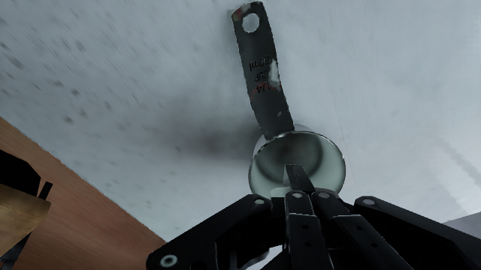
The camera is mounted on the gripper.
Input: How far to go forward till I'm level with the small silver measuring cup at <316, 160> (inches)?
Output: about 0.7 in
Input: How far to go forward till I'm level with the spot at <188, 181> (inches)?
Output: about 1.2 in
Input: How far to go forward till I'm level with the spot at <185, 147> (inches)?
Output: about 0.6 in
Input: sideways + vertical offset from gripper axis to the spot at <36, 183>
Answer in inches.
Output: left: 13.9 in / down: 4.6 in
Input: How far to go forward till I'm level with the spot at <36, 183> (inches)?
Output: about 8.8 in
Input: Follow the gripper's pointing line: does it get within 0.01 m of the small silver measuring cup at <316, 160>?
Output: no
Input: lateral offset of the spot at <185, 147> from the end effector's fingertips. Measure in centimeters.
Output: left: 7.0 cm
